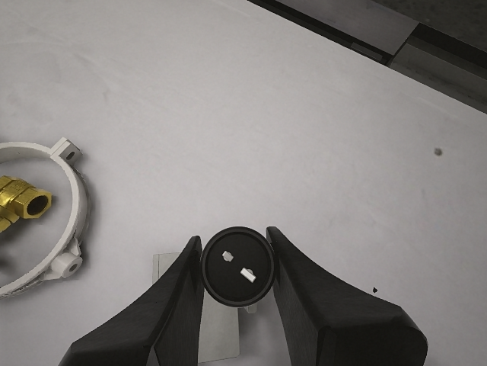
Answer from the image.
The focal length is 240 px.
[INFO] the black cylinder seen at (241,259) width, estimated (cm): 2.8
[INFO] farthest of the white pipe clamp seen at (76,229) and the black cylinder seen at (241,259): white pipe clamp
